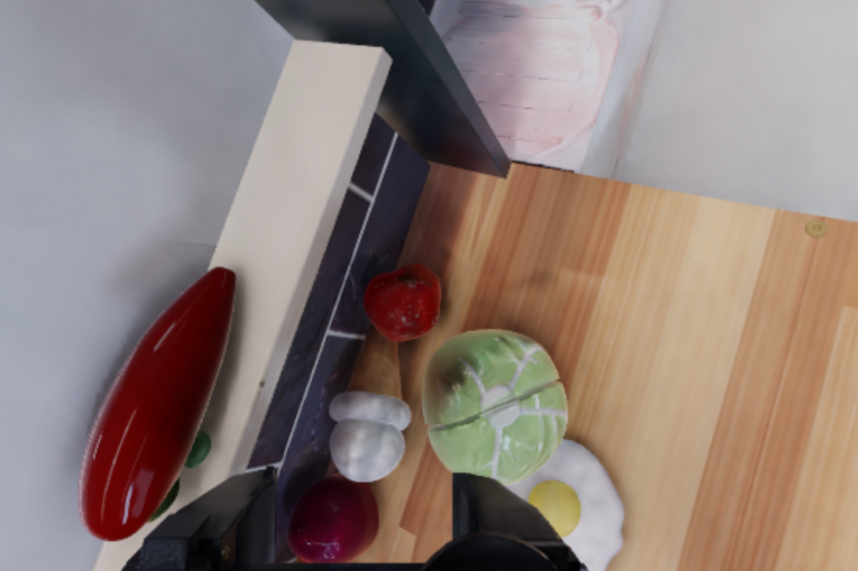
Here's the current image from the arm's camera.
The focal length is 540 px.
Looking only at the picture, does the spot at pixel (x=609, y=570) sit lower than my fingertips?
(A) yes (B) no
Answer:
A
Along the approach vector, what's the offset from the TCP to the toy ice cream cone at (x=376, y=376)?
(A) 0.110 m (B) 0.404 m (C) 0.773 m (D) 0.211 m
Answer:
A
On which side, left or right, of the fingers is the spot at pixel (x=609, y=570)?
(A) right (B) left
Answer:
A
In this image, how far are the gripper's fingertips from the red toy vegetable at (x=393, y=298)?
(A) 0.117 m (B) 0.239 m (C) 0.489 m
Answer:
A
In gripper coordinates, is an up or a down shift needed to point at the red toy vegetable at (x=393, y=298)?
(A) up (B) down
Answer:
A
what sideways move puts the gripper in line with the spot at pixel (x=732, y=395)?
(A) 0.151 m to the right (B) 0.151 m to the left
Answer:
A
